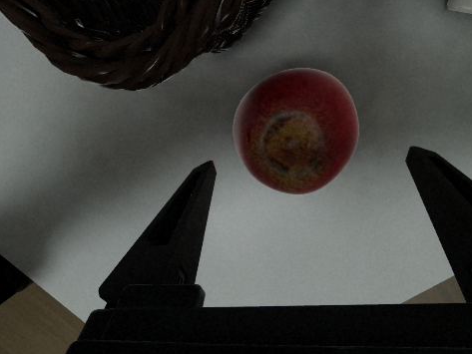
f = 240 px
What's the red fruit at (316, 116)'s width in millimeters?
69 mm.
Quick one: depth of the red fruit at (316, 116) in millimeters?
120 mm.
